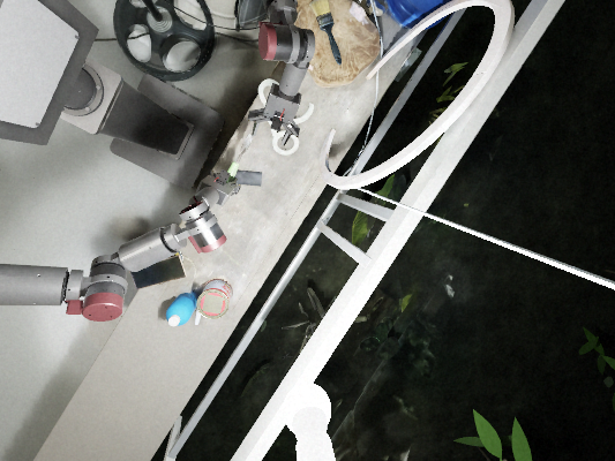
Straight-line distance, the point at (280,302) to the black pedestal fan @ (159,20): 1.59 m.
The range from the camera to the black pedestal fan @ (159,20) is 1.42 m.
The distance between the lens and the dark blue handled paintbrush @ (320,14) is 1.06 m.
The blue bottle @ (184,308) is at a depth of 1.10 m.
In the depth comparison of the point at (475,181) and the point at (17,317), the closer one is the point at (17,317).
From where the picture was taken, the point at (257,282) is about 1.25 m away.
